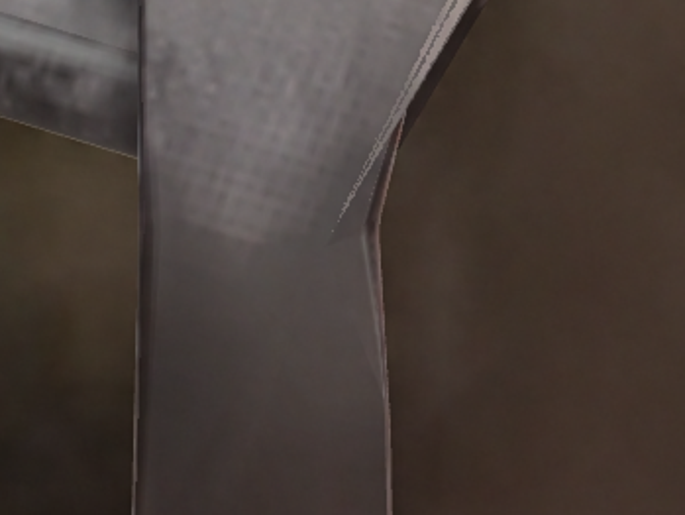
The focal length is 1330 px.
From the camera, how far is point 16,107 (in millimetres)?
121

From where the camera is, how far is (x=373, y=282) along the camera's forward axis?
113mm

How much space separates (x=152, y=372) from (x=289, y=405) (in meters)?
0.012

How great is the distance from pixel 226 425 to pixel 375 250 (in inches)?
0.78

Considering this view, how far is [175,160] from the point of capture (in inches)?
4.50

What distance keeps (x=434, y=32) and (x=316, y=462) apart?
4.0cm

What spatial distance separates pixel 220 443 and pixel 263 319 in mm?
11

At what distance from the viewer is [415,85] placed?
118 millimetres

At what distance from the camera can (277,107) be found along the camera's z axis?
0.381ft

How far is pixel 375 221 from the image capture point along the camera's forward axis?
115mm

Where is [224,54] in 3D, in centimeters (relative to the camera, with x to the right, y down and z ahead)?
(-1.0, -1.8, 11.7)

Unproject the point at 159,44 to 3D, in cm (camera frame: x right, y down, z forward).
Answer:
(-1.6, -1.9, 11.7)

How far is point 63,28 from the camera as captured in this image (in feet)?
0.398

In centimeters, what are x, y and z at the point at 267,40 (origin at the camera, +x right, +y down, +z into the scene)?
(-0.7, -1.9, 11.8)

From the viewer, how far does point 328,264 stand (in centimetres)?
11.3

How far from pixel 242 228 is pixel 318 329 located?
11mm

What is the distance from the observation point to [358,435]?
4.30 inches
